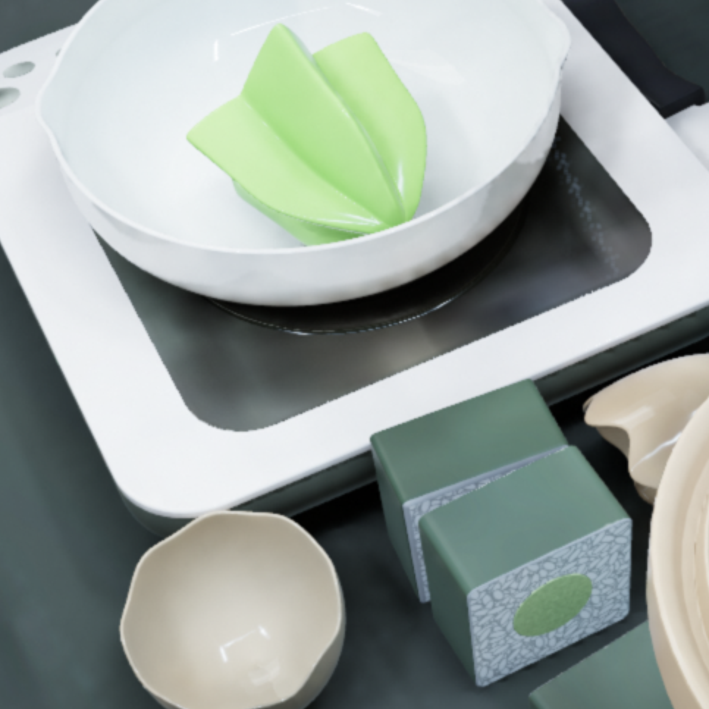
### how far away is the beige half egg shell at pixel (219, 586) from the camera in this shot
16.9 inches

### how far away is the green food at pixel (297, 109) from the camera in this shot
17.1 inches

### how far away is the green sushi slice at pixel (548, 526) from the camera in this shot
15.6 inches

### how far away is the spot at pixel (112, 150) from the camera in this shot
18.8 inches

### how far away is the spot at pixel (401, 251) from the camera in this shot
16.6 inches

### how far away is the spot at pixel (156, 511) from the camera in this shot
16.4 inches

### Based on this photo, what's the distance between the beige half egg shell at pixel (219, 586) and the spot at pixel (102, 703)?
1.4 inches

